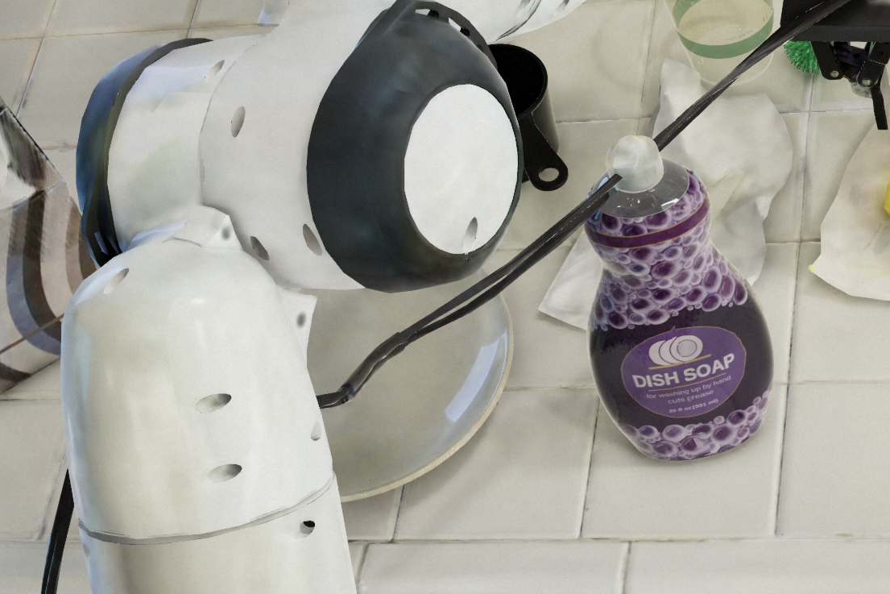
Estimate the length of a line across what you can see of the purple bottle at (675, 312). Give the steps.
True size ≈ 9.7 cm
Edge pixels: (588, 355), (745, 279)
Size in the image = √((745 - 588)² + (355 - 279)²) = 174 px
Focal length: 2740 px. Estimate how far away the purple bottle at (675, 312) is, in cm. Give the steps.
Depth = focal length × true size / size in the image = 2740 × 9.7 / 174 = 152.7 cm
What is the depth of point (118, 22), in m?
1.971
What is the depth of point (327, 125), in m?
1.100
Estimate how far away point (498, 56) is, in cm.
177.4
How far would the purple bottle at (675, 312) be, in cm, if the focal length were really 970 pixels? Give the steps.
Depth = focal length × true size / size in the image = 970 × 9.7 / 174 = 54.1 cm
